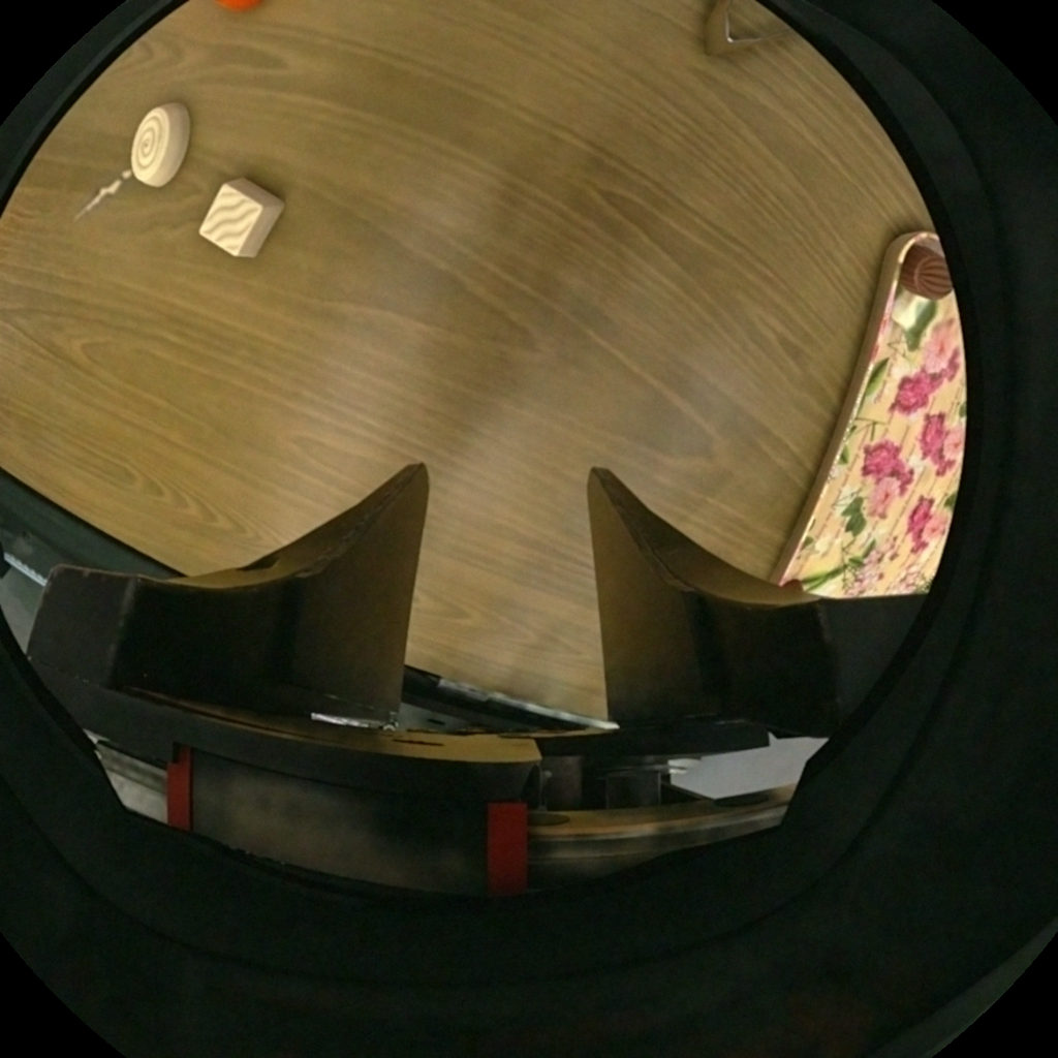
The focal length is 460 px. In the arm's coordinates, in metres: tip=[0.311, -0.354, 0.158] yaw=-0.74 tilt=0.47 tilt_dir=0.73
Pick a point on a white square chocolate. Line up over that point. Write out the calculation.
White square chocolate: at (254, 211)
Where the gripper would land: (505, 380)
Error right in the picture ~ -0.099 m
Error up in the picture ~ 0.087 m
Picture right, in the arm's axes = (cos(yaw), sin(yaw)) = (cos(-0.74), sin(-0.74)) = (0.738, -0.674)
Picture up, in the arm's axes = (-sin(yaw), cos(yaw)) = (0.674, 0.738)
Move = error right * picture right + error up * picture up = -0.099 * (0.738, -0.674) + 0.087 * (0.674, 0.738) = (-0.014, 0.131) m
Target = tip + move = (0.311, -0.354) + (-0.014, 0.131) = (0.297, -0.223) m
Length of the move = sqrt((-0.014)**2 + 0.131**2) = 0.132 m
Lined up before the move (within 0.02 m)? 0.132 >= 0.02, so no
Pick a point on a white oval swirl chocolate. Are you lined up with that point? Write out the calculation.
White oval swirl chocolate: at (170, 152)
Where the gripper would land: (505, 380)
Error right in the picture ~ -0.145 m
Error up in the picture ~ 0.129 m
Picture right, in the arm's axes = (cos(yaw), sin(yaw)) = (cos(-0.74), sin(-0.74)) = (0.738, -0.674)
Picture up, in the arm's axes = (-sin(yaw), cos(yaw)) = (0.674, 0.738)
Move = error right * picture right + error up * picture up = -0.145 * (0.738, -0.674) + 0.129 * (0.674, 0.738) = (-0.020, 0.193) m
Target = tip + move = (0.311, -0.354) + (-0.020, 0.193) = (0.291, -0.161) m
Length of the move = sqrt((-0.020)**2 + 0.193**2) = 0.194 m
Lined up (within 0.02 m)? 0.194 >= 0.02, so no
